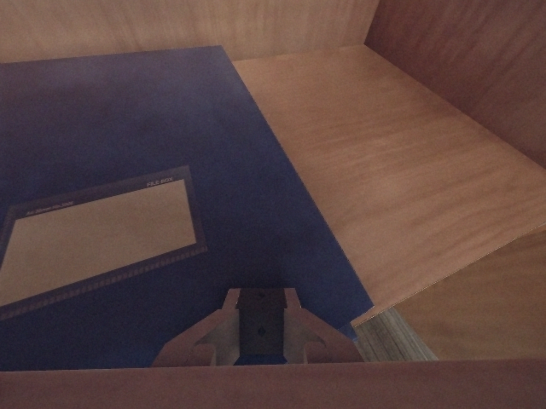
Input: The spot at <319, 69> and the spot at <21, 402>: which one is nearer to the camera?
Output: spot at <21, 402>
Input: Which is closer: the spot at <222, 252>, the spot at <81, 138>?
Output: spot at <222, 252>
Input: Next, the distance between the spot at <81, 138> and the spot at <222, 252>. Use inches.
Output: 5.5
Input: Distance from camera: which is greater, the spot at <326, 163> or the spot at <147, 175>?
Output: spot at <326, 163>
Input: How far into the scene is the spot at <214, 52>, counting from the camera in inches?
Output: 8.8
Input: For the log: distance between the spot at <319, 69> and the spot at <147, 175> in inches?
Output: 11.7
